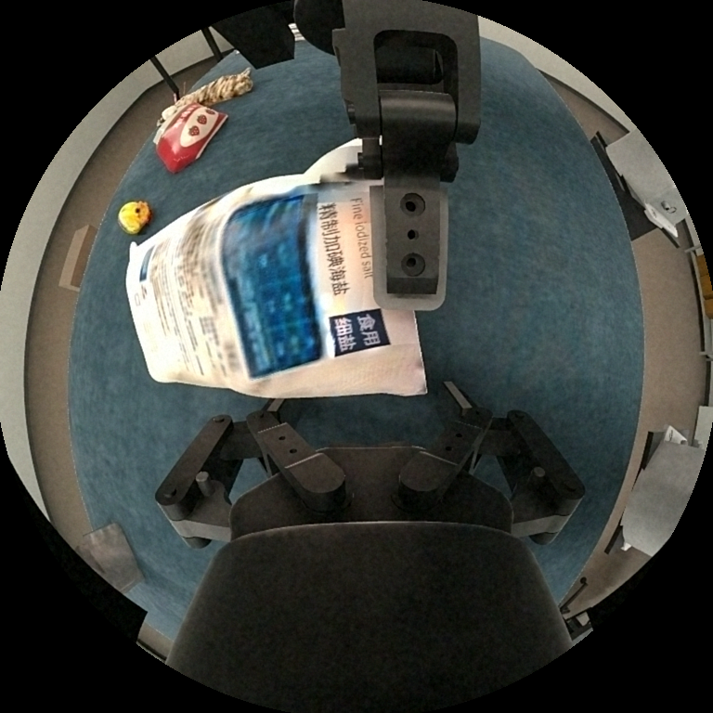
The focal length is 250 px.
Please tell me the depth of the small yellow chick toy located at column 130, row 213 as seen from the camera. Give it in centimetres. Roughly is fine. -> 15 centimetres
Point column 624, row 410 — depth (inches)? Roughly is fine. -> 6 inches
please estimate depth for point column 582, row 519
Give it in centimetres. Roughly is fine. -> 14 centimetres
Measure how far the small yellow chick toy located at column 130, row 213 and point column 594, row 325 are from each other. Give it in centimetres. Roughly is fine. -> 46 centimetres
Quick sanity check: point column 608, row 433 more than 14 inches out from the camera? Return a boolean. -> false
